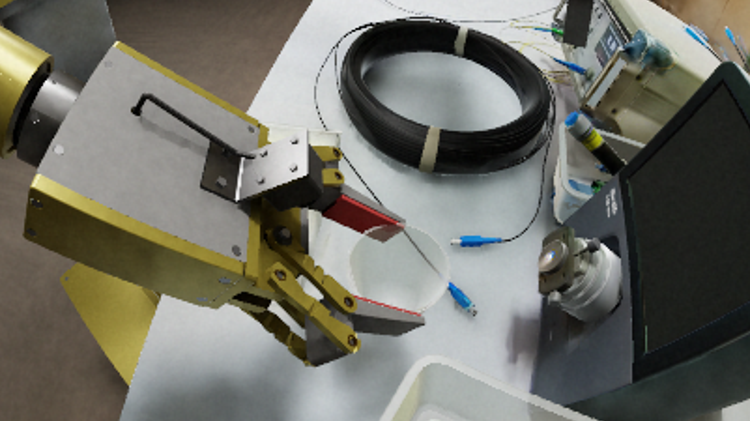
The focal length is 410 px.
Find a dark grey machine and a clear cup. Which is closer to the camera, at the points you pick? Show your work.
Dark grey machine: pixel (636, 326), depth: about 22.8 cm
Clear cup: pixel (421, 266), depth: about 28.5 cm
Comparison: 22.8 < 28.5
Closer: dark grey machine
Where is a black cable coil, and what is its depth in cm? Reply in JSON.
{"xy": [421, 148], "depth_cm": 46.0}
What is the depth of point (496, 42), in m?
0.63
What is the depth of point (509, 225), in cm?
43.7
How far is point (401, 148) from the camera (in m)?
0.47
